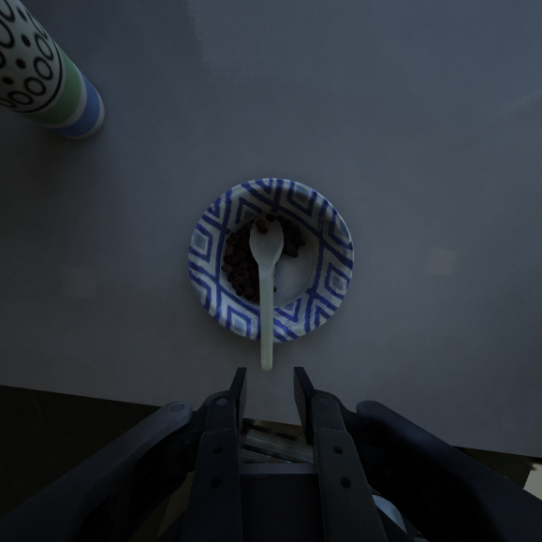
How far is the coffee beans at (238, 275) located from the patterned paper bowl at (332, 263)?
It's about 9.9 centimetres.

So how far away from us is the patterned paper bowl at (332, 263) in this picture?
About 17.4 centimetres from the camera.

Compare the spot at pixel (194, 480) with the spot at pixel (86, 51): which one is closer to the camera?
The spot at pixel (194, 480).

